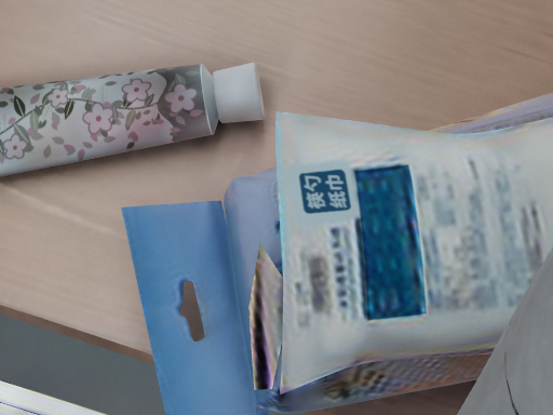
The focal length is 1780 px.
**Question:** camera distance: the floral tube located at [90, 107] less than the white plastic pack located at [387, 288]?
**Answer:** No.

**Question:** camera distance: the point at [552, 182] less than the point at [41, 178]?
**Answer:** Yes.

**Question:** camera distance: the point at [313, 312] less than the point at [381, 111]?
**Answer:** Yes.

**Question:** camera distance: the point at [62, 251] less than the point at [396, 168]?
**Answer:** No.

